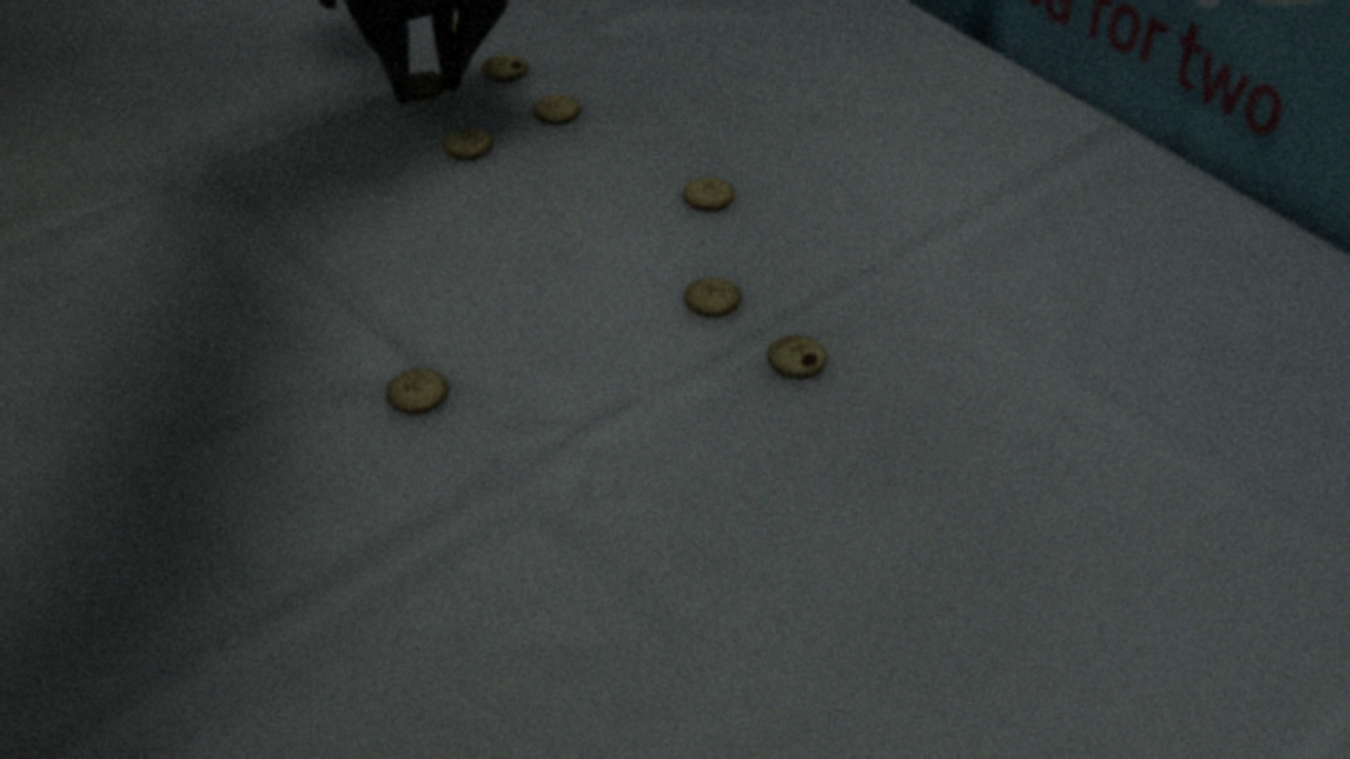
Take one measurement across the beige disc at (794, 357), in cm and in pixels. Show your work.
True size ≈ 2.5 cm
Endpoints: (767, 357), (828, 357)
Size in the image = 828 - 767 = 61 px
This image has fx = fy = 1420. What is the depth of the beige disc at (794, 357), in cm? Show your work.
Depth = focal length × true size / size in the image = 1420 × 2.5 / 61 = 58.2 cm
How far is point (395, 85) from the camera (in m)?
0.69
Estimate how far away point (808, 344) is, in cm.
58.6
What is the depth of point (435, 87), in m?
0.72
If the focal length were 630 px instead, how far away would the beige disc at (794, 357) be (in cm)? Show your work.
Depth = focal length × true size / size in the image = 630 × 2.5 / 61 = 25.8 cm
